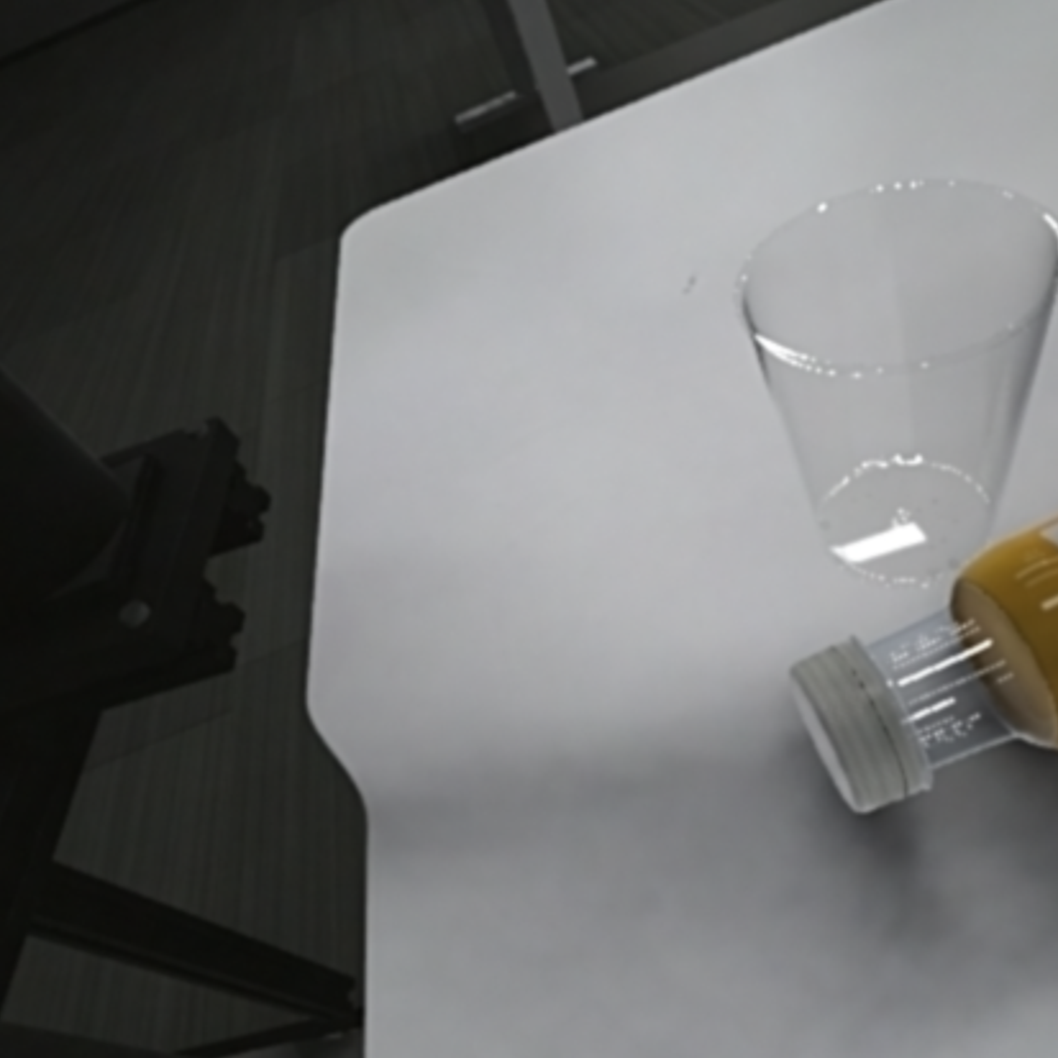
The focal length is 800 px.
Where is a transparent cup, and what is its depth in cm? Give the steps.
Pixel: (964, 293)
Edges: (824, 552), (930, 179)
Apparent span = √((930 − 824)² + (552 − 179)²) = 388 px
Real span ≈ 10.8 cm
Distance = focal length × real span / apparent span = 800 × 10.8 / 388 = 22.3 cm
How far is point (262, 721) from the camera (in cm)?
127.4
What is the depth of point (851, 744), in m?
0.177
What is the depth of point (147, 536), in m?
0.325
